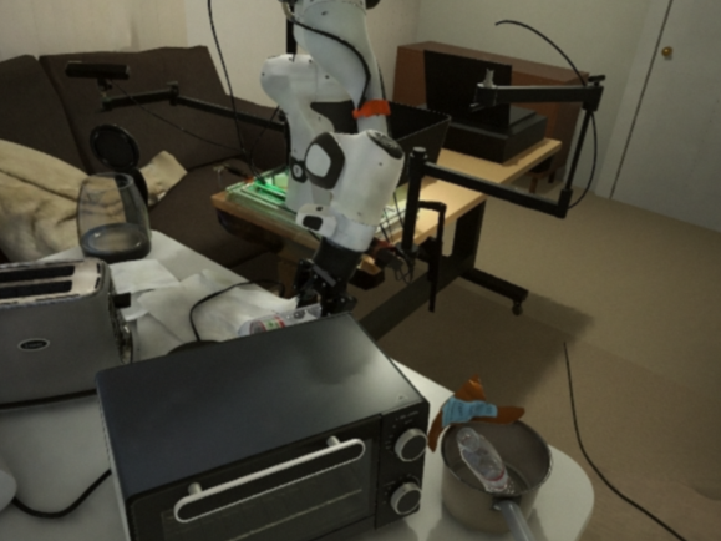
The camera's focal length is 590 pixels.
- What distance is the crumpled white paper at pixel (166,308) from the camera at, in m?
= 1.169
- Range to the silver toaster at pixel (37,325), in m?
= 0.877
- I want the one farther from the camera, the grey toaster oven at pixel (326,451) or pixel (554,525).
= pixel (554,525)
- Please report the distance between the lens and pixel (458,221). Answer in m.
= 2.505
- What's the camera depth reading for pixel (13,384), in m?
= 0.902
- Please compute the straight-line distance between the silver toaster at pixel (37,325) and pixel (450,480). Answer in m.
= 0.640
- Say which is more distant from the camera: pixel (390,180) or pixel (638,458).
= pixel (638,458)
